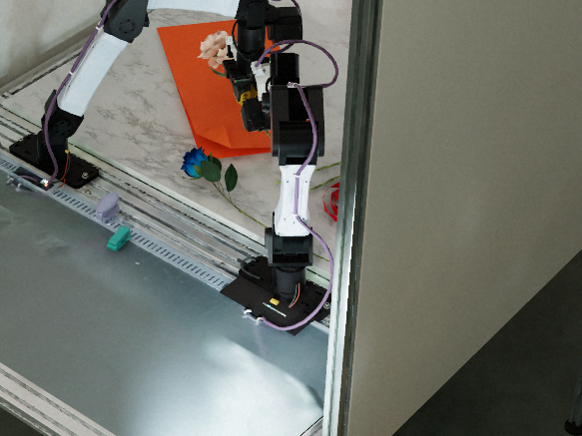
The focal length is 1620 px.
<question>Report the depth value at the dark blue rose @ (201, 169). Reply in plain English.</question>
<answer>The estimated depth of the dark blue rose @ (201, 169) from the camera is 3.22 m.</answer>
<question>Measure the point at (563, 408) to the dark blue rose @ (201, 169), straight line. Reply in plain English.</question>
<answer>The distance of the point at (563, 408) from the dark blue rose @ (201, 169) is about 1.24 m.</answer>
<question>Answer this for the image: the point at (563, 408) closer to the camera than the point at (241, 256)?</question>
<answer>No</answer>
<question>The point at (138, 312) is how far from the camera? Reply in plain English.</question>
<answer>The point at (138, 312) appears at a camera distance of 2.98 m.</answer>
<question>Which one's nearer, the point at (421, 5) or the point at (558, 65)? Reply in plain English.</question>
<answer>Of the two, the point at (421, 5) and the point at (558, 65), the one nearest the camera is the point at (421, 5).</answer>
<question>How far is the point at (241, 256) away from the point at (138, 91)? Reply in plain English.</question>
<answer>The point at (138, 91) lies at a distance from the point at (241, 256) of about 0.60 m.</answer>
